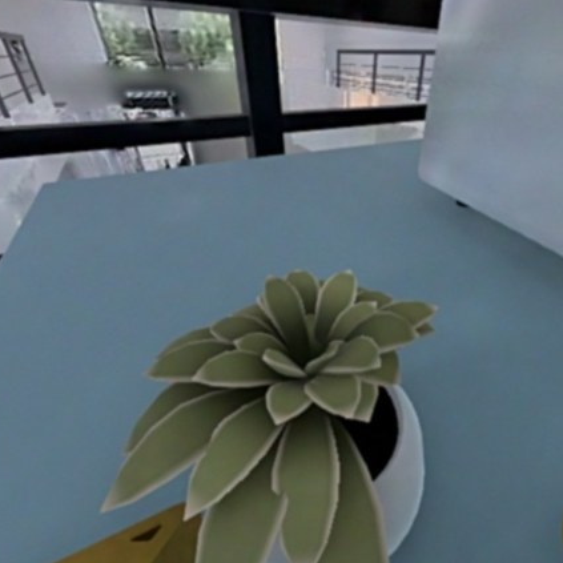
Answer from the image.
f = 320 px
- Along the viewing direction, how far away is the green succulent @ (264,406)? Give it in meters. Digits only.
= 0.078
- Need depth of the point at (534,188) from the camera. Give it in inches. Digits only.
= 6.6
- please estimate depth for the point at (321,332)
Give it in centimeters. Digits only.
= 9.2
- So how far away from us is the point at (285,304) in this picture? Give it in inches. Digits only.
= 3.7
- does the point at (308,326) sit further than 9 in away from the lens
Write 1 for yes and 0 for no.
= 0
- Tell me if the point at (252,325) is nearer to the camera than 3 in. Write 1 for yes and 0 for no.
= 0
